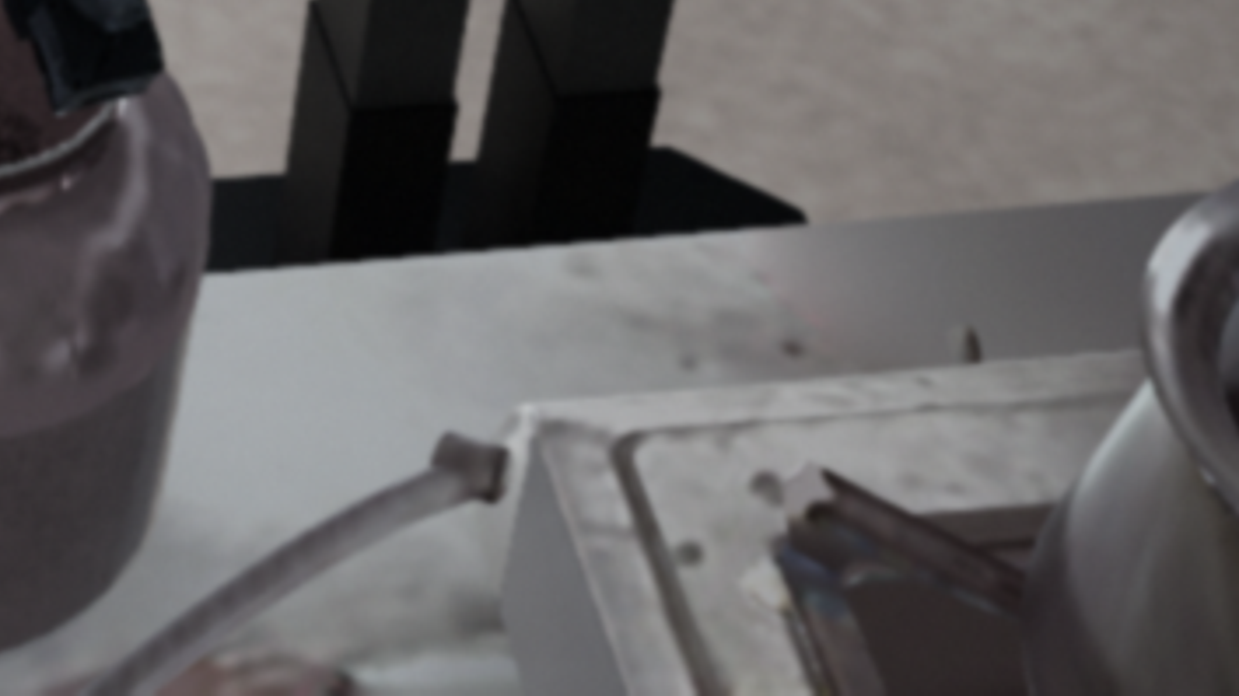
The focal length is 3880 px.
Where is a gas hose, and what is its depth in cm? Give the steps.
Position in the image: (379, 515)
Edges: (98, 676), (506, 447)
Span in pixels = √((506 − 98)² + (676 − 447)²) = 468 px
True span ≈ 12.7 cm
Depth = focal length × true span / span in pixels = 3880 × 12.7 / 468 = 105.3 cm
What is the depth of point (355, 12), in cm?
169.1
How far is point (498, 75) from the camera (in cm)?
180.3
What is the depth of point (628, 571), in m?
1.01
